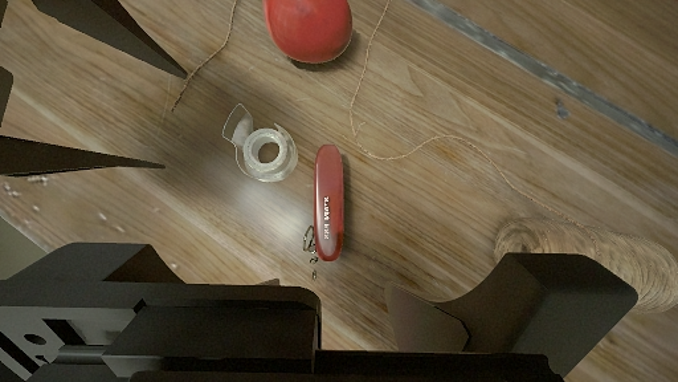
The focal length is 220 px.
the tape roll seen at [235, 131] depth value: 24.2 centimetres
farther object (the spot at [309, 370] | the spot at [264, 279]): the spot at [264, 279]
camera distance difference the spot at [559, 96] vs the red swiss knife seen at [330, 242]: 5.0 centimetres
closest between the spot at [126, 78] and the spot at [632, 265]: the spot at [632, 265]
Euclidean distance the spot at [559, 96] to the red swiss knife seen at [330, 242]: 30.5 centimetres
